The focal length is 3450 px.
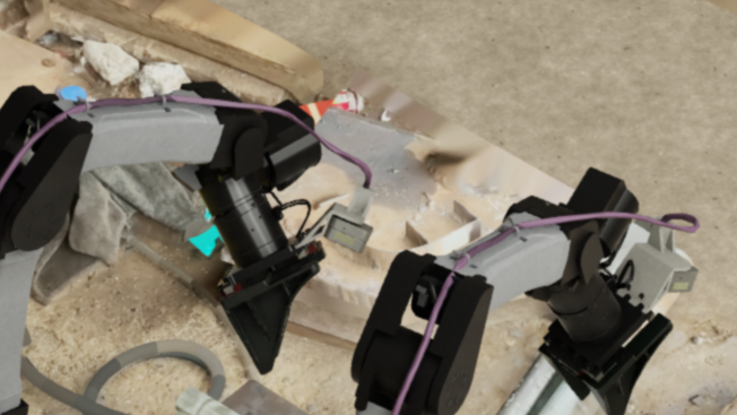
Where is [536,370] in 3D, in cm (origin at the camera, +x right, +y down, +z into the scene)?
(17.3, 16.8, 355.2)

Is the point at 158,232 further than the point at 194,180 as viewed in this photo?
Yes

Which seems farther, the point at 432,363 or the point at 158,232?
the point at 158,232

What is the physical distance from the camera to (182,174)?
3338 millimetres

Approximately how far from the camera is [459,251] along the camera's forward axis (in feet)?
10.02

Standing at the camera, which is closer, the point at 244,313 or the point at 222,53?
the point at 244,313

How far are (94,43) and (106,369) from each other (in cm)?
51.3

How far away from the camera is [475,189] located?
370.7cm

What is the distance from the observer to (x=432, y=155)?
3.74m

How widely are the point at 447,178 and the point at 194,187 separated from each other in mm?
452

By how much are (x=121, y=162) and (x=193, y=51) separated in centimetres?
76.5

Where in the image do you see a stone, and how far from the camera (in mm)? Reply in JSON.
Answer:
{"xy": [114, 74], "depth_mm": 3922}

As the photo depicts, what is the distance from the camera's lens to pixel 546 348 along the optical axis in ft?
11.00

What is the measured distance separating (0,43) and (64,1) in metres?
0.09

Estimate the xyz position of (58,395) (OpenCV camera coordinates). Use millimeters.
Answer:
(-319, 193, 3549)

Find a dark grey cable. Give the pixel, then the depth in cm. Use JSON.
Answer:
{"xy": [211, 360], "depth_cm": 360.2}

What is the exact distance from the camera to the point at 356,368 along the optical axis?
9.947ft

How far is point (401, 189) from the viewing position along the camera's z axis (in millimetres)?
3702

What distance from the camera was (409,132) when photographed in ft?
12.36
